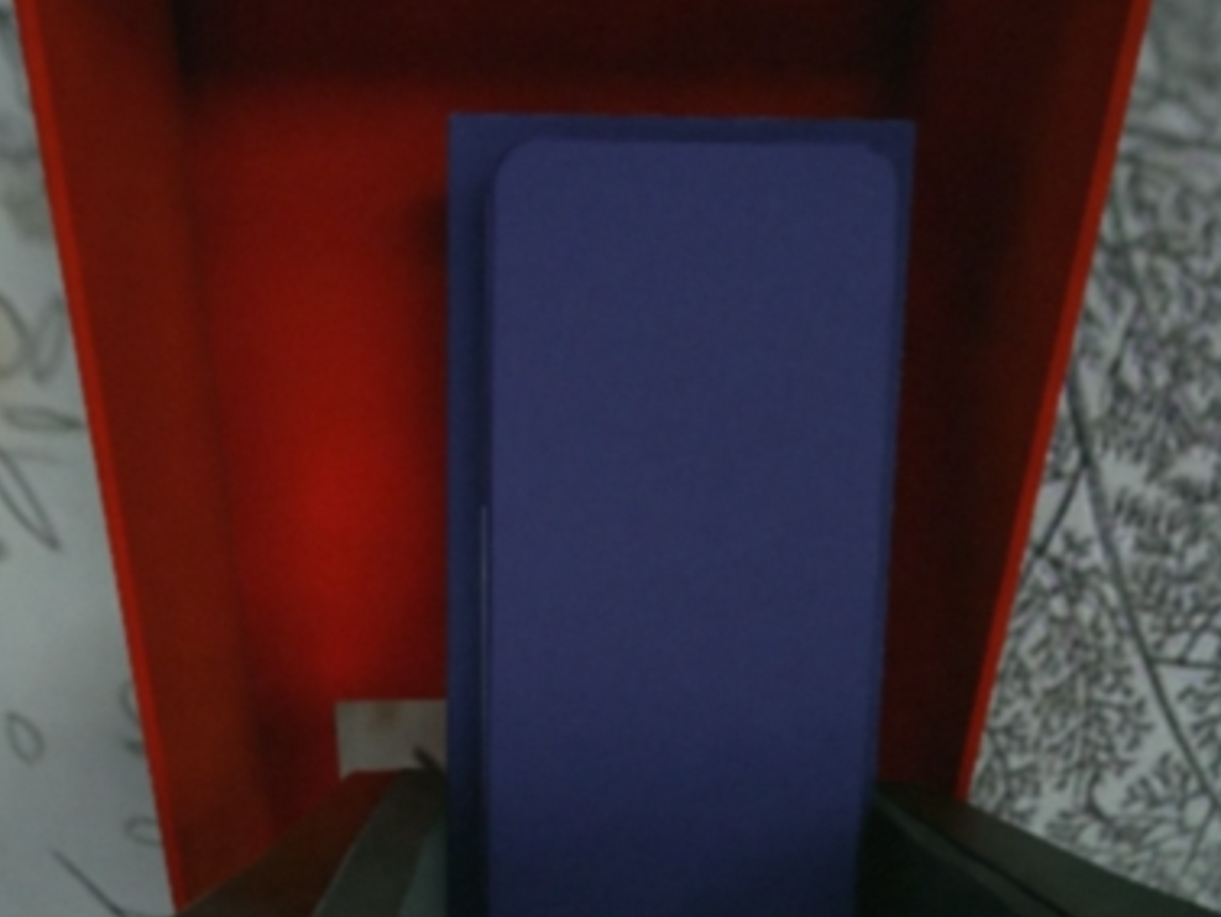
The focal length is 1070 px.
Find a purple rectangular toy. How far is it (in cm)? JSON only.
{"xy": [704, 834], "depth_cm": 7.4}
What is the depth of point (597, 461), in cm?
7.0
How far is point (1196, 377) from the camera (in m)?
0.104
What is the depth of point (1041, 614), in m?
0.115
